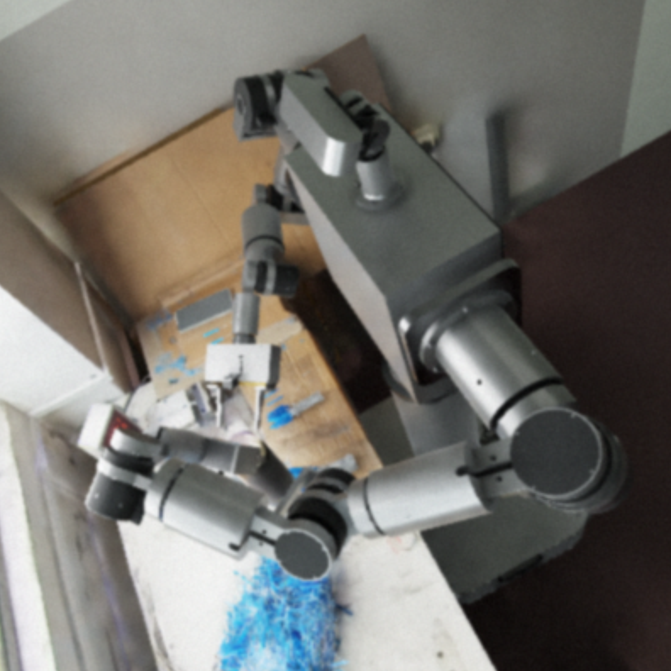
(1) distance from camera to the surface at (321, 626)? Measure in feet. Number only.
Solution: 3.8
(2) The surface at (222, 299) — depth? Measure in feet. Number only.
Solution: 5.7
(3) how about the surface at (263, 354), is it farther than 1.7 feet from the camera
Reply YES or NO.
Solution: YES
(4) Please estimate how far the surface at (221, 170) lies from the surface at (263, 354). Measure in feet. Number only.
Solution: 2.2
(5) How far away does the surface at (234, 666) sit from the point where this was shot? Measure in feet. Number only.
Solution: 3.8
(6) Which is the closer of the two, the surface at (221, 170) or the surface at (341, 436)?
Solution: surface at (341, 436)
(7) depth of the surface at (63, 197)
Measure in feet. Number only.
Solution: 5.5
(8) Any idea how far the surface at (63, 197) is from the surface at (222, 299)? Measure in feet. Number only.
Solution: 1.6
